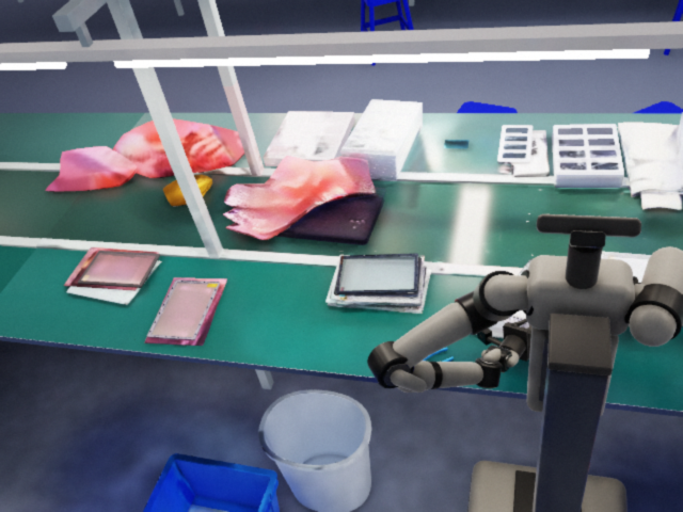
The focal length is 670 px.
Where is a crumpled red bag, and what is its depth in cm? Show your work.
Pixel: (301, 187)
Endpoints: (228, 218), (364, 160)
Apparent size = √((364 - 228)² + (218 - 160)²) = 148 px
Real size ≈ 53.5 cm
Distance from the camera = focal length · real size / apparent size = 670 · 53.5 / 148 = 242.2 cm
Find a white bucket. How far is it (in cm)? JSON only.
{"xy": [323, 430], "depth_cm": 244.1}
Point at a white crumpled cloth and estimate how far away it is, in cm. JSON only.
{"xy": [651, 144], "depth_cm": 235.5}
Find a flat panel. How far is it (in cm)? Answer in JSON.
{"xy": [102, 265], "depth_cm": 233.1}
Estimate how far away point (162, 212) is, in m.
2.544
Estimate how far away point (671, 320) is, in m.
1.227
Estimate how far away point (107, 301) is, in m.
2.229
